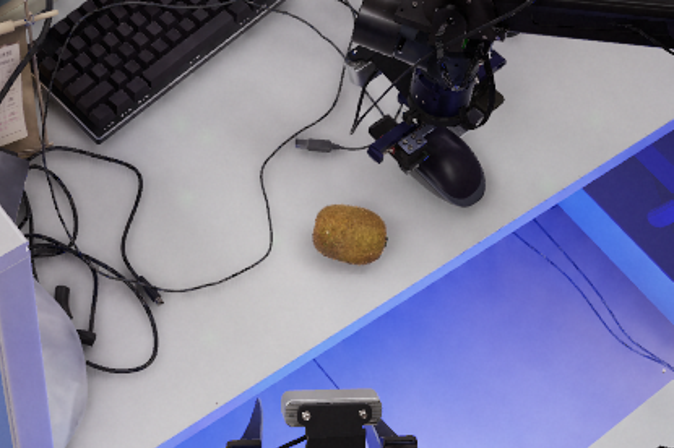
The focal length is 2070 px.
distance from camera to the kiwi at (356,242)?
Roughly 6.5 ft.
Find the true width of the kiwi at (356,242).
Roughly 0.2 ft.
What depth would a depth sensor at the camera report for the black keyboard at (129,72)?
Roughly 6.8 ft.
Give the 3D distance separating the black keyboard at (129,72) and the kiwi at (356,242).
Roughly 1.0 ft.
